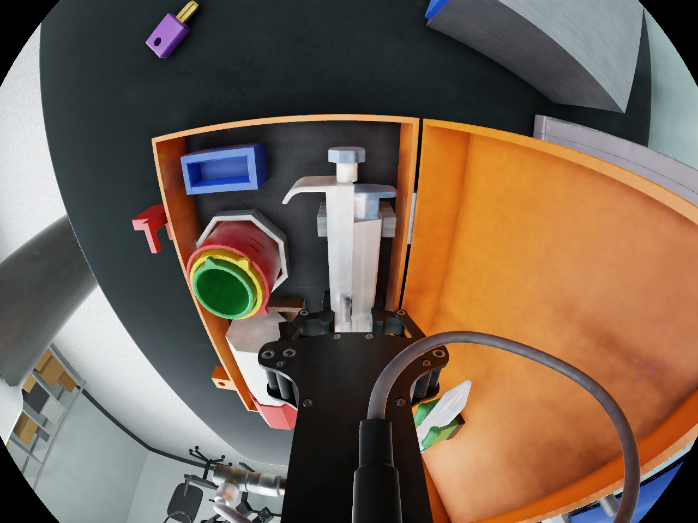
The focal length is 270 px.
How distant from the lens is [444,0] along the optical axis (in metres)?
0.075

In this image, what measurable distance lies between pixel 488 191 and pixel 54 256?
0.566 m

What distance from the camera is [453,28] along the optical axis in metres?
0.100

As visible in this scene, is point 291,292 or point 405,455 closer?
point 405,455

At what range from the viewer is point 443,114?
0.141m

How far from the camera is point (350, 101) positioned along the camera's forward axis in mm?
138

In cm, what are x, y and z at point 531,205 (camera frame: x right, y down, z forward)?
(7.3, -2.2, 8.8)

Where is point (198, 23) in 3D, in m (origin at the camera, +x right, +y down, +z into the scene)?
(-0.096, -0.151, 0.103)

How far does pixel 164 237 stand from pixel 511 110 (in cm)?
27.4

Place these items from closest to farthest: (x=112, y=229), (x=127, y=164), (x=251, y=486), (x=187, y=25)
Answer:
(x=251, y=486) < (x=187, y=25) < (x=127, y=164) < (x=112, y=229)

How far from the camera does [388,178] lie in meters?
0.159

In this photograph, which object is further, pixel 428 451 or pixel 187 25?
pixel 428 451

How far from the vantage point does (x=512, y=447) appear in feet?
0.320

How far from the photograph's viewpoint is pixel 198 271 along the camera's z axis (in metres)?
0.136

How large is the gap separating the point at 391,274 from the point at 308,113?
11.9cm

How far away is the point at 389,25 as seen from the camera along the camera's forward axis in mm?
112

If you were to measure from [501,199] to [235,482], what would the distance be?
154 millimetres
